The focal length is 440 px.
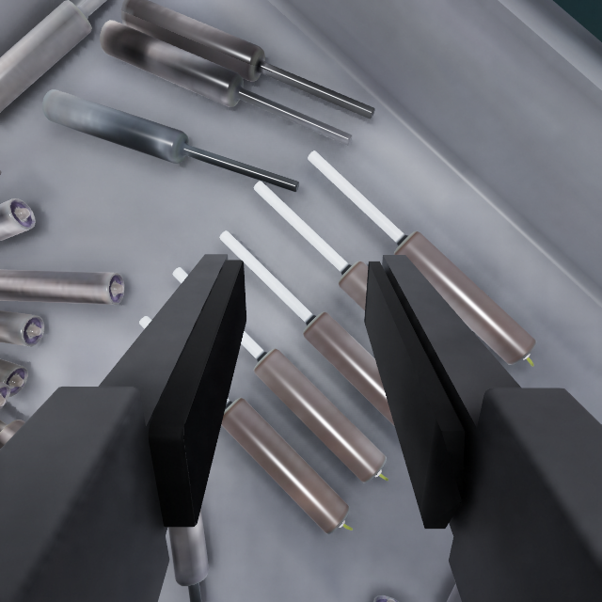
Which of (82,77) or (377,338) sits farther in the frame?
(82,77)

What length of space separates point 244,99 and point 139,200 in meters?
0.048

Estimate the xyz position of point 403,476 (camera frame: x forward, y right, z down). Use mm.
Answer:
(138, 32, 55)

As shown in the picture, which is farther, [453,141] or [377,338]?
[453,141]

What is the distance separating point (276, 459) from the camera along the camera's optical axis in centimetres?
13.2

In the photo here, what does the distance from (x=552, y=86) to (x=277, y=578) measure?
0.157m

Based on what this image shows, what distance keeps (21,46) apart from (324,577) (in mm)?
196

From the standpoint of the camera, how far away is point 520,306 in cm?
13.6

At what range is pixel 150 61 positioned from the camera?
14.1cm

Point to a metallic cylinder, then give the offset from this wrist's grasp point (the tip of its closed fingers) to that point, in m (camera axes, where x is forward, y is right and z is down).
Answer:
(88,112), offset (0.060, -0.069, -0.059)

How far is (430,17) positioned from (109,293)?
119 mm

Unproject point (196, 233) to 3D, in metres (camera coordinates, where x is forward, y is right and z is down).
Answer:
(0.147, -0.035, -0.022)

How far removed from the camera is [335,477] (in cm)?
14.0

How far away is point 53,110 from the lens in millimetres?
143

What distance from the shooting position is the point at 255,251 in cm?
14.5

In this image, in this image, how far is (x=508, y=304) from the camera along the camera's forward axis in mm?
136

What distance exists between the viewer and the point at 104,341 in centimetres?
14.9

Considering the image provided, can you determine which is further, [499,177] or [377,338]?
[499,177]
